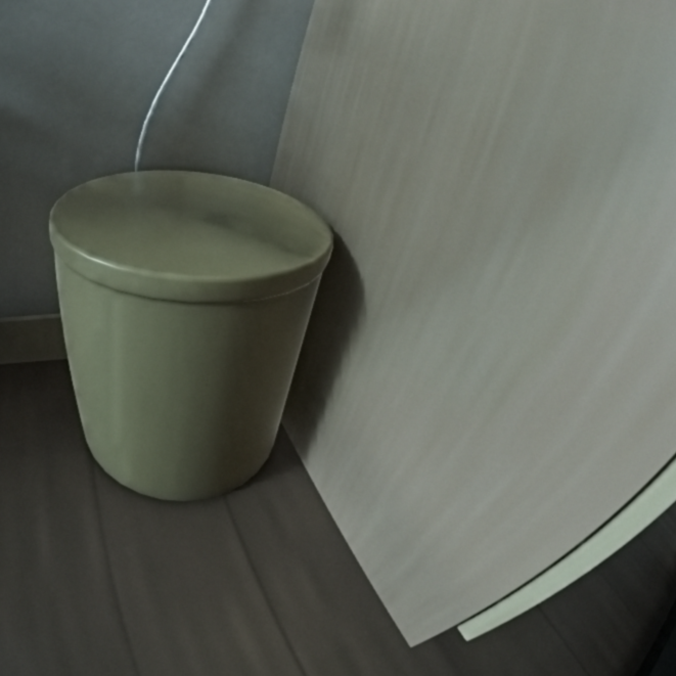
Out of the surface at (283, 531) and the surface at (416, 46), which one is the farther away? It would be the surface at (283, 531).
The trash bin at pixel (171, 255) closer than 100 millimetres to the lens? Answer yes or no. No.
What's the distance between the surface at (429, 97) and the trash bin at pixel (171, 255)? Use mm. About 230 millimetres.
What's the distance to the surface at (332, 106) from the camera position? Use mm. Its depth is about 383 millimetres.
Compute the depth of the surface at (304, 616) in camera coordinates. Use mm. It's about 349 millimetres away.
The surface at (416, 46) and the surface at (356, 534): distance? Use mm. Close to 485 millimetres.
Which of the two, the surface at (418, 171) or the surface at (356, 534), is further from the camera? The surface at (356, 534) is farther.
